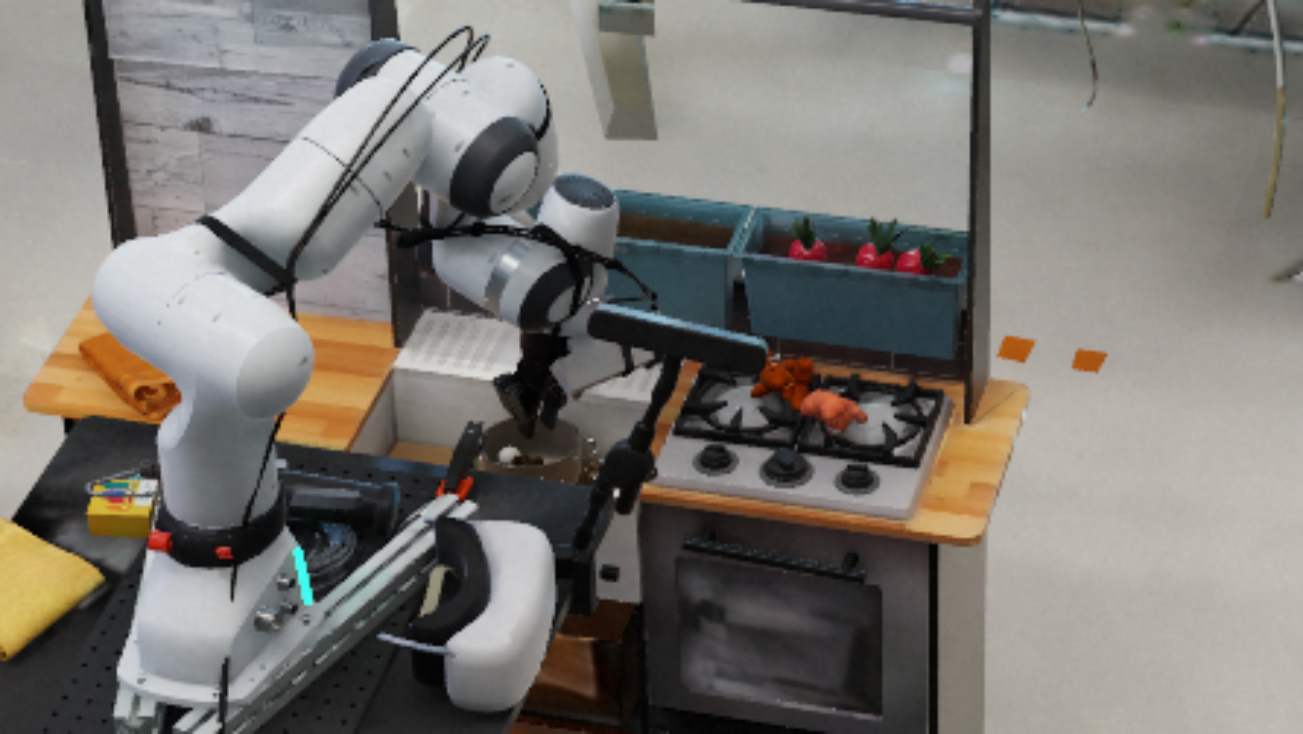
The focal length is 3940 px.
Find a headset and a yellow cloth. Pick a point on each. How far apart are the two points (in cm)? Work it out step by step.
Headset: at (503, 577), depth ≈ 384.2 cm
Yellow cloth: at (18, 571), depth ≈ 399.4 cm
Offset across the image ≈ 49.3 cm
Depth offset = 399.4 - 384.2 = 15.2 cm
Total distance = √(offset across the image² + depth offset²) = √(49.3² + 15.2²) = 51.6 cm
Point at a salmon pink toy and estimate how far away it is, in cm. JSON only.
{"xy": [842, 419], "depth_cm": 432.0}
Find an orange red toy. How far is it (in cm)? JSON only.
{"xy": [784, 375], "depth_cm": 436.8}
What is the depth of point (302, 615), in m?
3.841
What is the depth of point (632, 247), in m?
4.435
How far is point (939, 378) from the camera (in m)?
4.465
